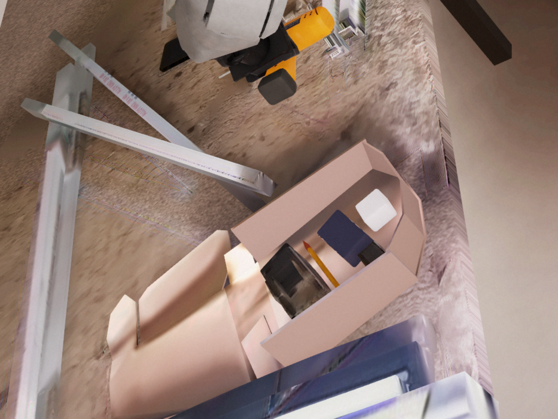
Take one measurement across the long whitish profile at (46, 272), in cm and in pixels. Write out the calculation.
Physical size ≈ 7.7 cm
Endpoints: (27, 270), (69, 275)
Apparent size = √((69 − 27)² + (275 − 270)²) = 42 px
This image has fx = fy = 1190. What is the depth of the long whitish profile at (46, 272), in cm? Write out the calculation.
Depth = focal length × physical size ÷ apparent size = 1190 × 7.7 ÷ 42 = 218.2 cm
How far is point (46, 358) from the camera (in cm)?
200.6
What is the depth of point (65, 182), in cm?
233.3
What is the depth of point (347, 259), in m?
1.622
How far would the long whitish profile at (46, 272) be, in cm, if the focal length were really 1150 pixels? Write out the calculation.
Depth = focal length × physical size ÷ apparent size = 1150 × 7.7 ÷ 42 = 210.8 cm
